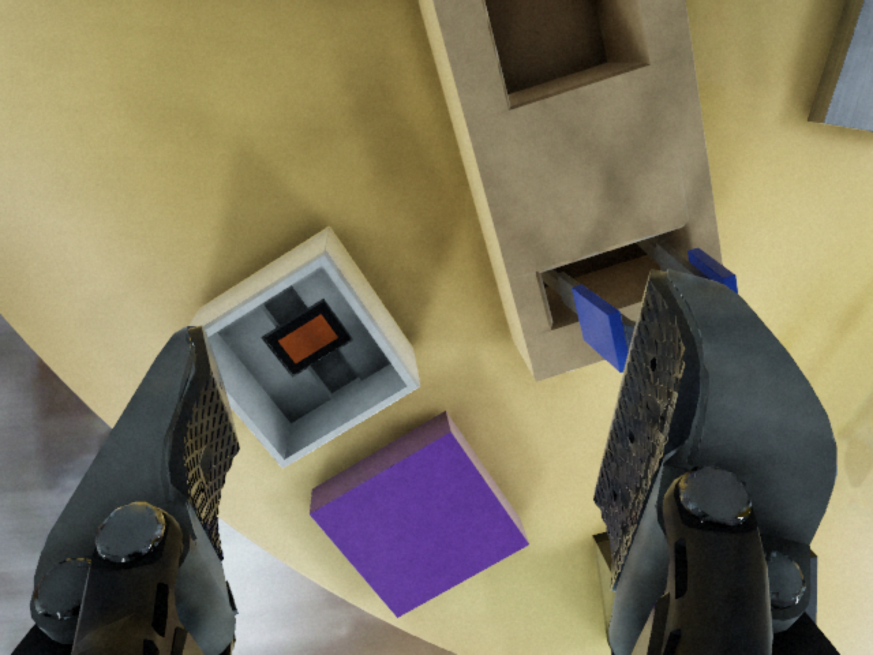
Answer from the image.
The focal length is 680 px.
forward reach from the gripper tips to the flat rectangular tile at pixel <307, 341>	78 mm
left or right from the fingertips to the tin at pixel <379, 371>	left
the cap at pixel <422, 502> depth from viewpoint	274 mm
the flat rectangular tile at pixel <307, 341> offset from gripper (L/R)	43 mm to the left
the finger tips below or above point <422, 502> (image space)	above
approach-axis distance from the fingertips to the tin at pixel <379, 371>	75 mm
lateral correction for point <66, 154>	120 mm to the left
